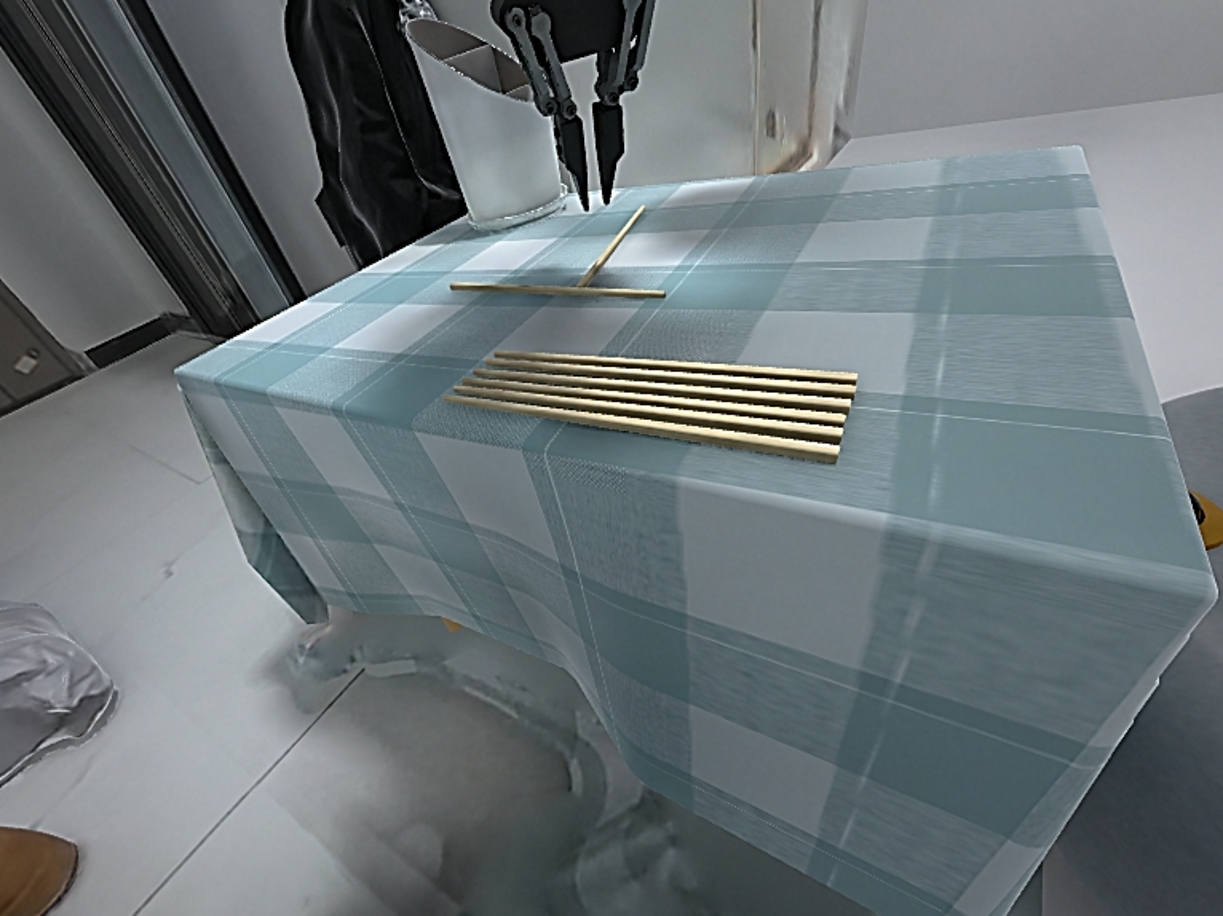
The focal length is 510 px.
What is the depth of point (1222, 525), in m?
0.319
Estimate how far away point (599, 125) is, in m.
0.328
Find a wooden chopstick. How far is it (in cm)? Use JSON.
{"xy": [599, 394], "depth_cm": 25.2}
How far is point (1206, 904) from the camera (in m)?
0.268
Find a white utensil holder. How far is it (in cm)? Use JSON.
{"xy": [497, 139], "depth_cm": 49.9}
